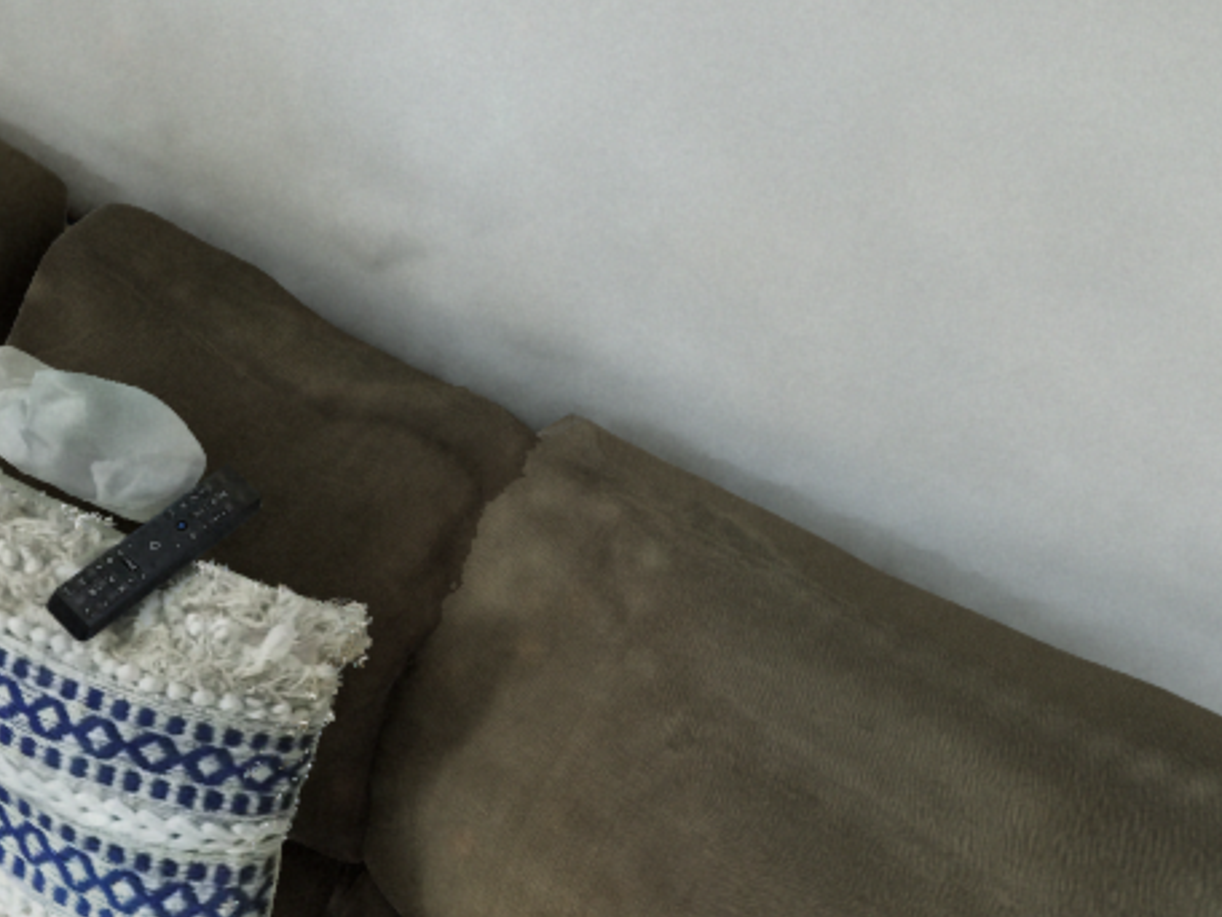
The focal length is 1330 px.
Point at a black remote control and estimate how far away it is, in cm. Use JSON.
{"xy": [95, 601], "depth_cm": 99.5}
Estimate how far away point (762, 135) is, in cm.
100.4
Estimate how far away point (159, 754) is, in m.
1.031
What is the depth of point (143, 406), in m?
1.059
